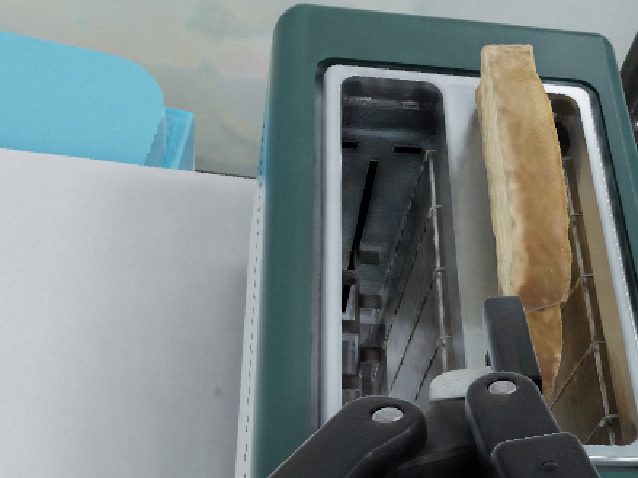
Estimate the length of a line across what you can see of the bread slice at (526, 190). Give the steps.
Real span: about 10.3 cm
Edges: (508, 45), (551, 393)
Span in the image = sqrt((551 - 508)^2 + (393 - 45)^2) = 351 px
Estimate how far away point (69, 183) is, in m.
0.496
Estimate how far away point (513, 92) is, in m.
0.284
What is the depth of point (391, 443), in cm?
14.9
